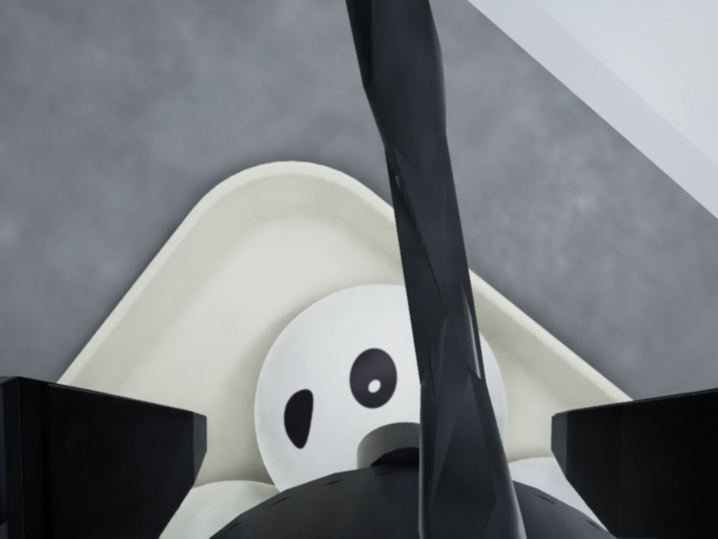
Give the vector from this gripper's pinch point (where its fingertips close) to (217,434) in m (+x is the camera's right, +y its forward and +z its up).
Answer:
(-0.049, 0.038, -0.012)

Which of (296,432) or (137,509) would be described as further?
(296,432)

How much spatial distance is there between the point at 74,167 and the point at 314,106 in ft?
0.253

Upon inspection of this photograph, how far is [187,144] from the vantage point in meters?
0.194

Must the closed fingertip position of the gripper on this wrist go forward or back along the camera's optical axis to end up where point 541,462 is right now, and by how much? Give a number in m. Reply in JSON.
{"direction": "forward", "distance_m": 0.020}

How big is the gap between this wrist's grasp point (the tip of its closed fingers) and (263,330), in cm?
5.4

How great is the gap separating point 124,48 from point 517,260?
138 millimetres

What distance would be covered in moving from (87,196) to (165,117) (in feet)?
0.113

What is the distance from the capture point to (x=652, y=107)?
191 mm

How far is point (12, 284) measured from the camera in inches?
7.72

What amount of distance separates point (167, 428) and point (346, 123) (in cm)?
10.8

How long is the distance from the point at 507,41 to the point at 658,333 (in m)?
0.102

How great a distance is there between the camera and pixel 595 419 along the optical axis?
0.130m

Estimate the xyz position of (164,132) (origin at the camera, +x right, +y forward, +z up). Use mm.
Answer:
(-60, 194, 43)

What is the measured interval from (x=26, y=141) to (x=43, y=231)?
1.11 inches

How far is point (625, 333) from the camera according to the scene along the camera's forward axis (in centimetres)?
19.6

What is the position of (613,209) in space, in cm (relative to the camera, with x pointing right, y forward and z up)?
(7.9, 19.5, 1.9)

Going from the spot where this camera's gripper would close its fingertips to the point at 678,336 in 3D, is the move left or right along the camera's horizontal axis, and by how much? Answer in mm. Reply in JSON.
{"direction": "right", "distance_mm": 95}

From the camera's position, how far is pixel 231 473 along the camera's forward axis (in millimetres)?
195

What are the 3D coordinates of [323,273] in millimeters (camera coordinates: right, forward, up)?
(-11, 192, -1)

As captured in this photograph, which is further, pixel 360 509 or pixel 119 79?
pixel 119 79

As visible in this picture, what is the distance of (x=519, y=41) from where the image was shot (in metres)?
0.193

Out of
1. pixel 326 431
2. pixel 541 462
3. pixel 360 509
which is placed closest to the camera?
pixel 360 509

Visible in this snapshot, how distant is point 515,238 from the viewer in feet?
0.640

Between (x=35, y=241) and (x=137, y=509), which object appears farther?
(x=35, y=241)

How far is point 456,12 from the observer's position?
193 mm

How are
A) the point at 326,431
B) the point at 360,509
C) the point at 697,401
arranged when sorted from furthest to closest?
the point at 326,431 > the point at 697,401 > the point at 360,509
